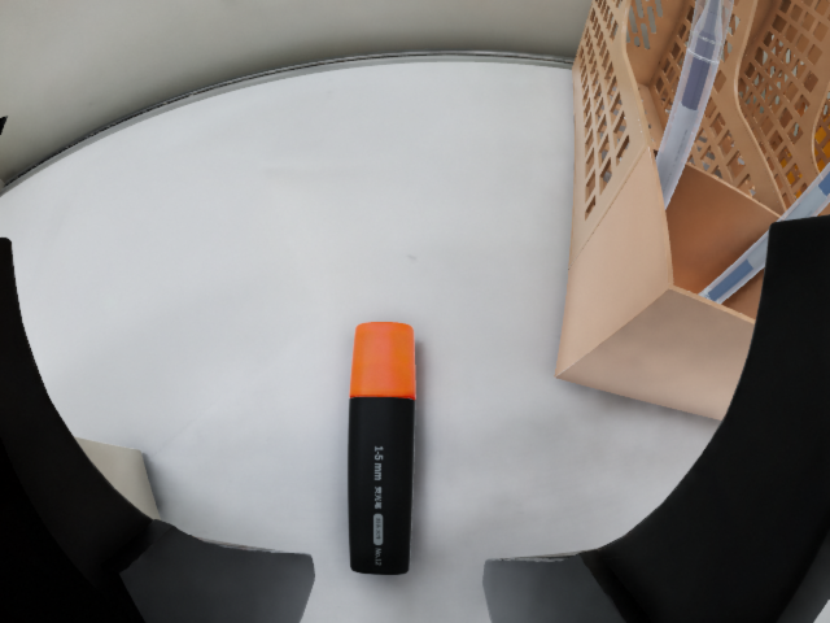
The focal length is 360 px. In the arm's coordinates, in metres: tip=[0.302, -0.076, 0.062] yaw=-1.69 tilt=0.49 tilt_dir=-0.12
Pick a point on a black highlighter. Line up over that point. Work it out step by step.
Black highlighter: at (391, 464)
Spot straight below the gripper: (399, 536)
Offset right in the image ≈ -0.002 m
Offset up in the image ≈ 0.029 m
Image right, in the arm's axes = (cos(yaw), sin(yaw)) = (cos(-1.69), sin(-1.69)) = (-0.119, -0.993)
Image up, in the arm's axes = (-sin(yaw), cos(yaw)) = (0.993, -0.119)
Move = offset right × image right + offset up × image up = -0.002 × (-0.119, -0.993) + 0.029 × (0.993, -0.119) = (0.029, -0.001) m
New position = tip + move = (0.302, -0.076) + (0.029, -0.001) = (0.331, -0.077) m
Length of the move = √(0.029² + (-0.001)²) = 0.029 m
Lined up already (within 0.02 m)? 0.029 ≥ 0.02, so no
